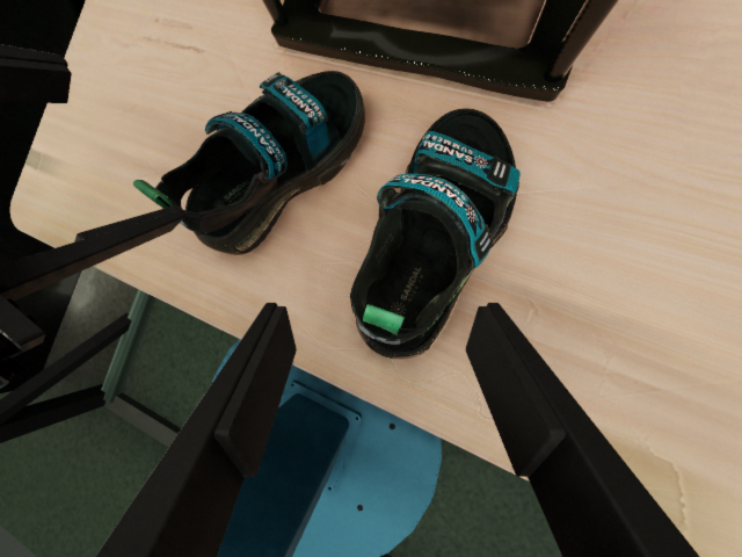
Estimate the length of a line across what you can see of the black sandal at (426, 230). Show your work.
Physical size ≈ 6.7 cm
Endpoints: (376, 199), (480, 264)
Size in the image = √((480 - 376)² + (264 - 199)²) = 123 px
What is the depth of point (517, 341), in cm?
6.9
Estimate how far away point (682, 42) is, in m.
0.18
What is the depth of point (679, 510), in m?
0.17
